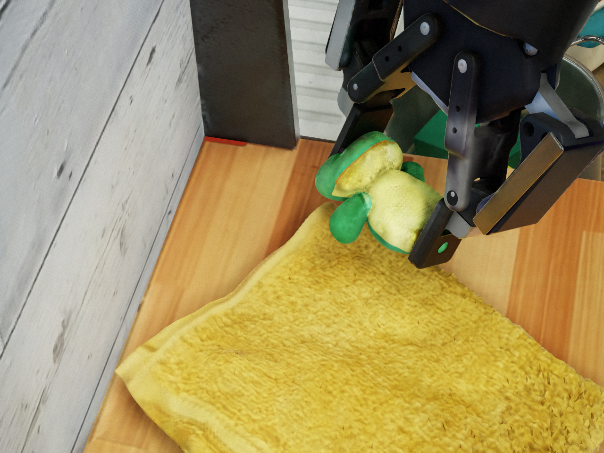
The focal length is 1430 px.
### distance from the point at [356, 291] to the point at [434, 140], in inches? Leave out the unit.
8.5

### Of the point at [531, 399] and the point at [434, 140], which lies nearer to the camera?
point at [531, 399]

### Give me the range from the camera to the point at [559, 339]. [inches] Leave out the unit.
26.3

